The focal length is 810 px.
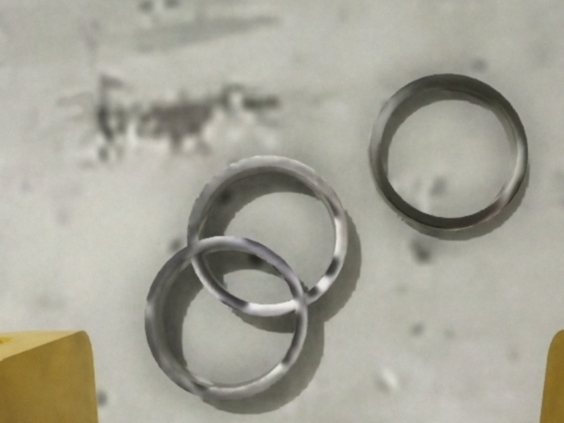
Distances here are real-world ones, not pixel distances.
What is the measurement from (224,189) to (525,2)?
0.07m

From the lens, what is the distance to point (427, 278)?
152 mm

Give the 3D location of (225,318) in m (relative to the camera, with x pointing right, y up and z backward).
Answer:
(-0.010, -0.020, -0.152)

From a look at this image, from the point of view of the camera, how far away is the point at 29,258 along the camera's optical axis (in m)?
0.15

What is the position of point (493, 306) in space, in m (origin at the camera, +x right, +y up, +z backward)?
(0.039, -0.018, -0.151)

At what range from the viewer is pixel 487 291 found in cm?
15.2

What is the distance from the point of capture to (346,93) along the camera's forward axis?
0.16 m

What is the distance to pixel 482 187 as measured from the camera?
0.505 ft

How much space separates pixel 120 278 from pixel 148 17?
51 millimetres

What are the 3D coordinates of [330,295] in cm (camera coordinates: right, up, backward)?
(0.9, -1.6, -15.2)

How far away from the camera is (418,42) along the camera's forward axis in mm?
157

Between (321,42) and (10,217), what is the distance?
6.8 centimetres

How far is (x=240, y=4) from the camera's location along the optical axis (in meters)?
0.16

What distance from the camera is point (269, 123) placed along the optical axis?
0.510 feet

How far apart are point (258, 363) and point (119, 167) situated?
1.79 inches

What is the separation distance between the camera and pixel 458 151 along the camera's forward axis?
0.507 ft

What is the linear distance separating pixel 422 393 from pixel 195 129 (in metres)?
0.07

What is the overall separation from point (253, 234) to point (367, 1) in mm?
50
